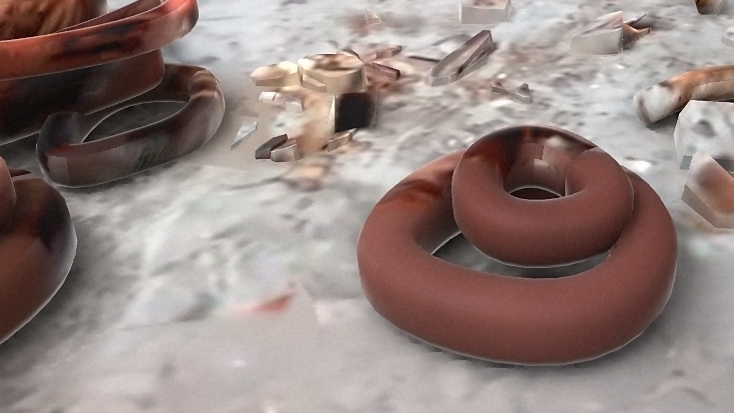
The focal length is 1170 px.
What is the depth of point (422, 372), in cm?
16.7
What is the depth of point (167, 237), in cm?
19.3
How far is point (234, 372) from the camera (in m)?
0.17
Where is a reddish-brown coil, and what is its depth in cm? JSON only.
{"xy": [467, 192], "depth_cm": 17.2}
